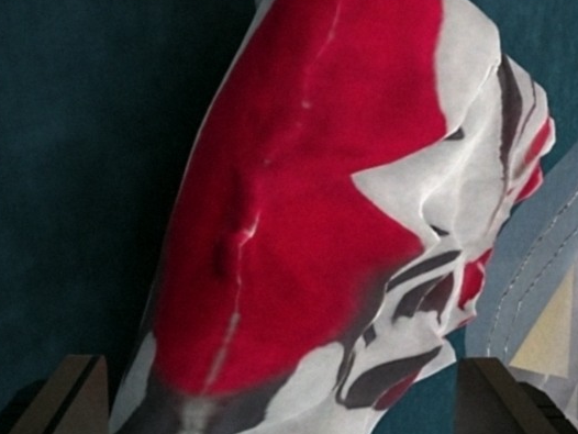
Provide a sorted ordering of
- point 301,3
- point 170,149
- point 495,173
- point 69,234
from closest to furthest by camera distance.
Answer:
point 301,3 < point 69,234 < point 170,149 < point 495,173

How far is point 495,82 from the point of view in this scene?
20.6 centimetres

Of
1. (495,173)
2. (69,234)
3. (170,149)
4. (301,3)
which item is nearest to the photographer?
(301,3)

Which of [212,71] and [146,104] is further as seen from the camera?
[212,71]

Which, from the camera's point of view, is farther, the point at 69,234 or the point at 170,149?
the point at 170,149

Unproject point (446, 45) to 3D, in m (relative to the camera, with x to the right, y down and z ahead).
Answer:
(0.038, -0.041, 0.177)

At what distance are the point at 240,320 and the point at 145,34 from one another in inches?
3.22

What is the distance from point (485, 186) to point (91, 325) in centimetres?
13.1

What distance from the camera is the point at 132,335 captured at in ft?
0.690

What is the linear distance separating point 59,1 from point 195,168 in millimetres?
50

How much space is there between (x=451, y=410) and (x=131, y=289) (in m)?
0.301

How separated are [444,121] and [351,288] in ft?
0.156

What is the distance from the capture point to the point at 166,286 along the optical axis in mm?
178

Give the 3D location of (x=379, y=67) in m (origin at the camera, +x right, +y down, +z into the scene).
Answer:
(0.021, -0.034, 0.170)

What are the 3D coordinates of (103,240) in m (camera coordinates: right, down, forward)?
(-0.049, 0.006, 0.196)

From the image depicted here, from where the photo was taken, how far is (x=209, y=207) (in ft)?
0.568

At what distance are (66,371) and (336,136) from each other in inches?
3.10

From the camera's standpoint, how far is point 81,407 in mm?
128

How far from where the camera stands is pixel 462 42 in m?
0.178

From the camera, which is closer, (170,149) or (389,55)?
(389,55)

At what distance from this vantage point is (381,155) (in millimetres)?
178

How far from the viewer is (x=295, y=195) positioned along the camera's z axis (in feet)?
0.571

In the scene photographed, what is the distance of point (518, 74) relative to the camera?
0.223 m
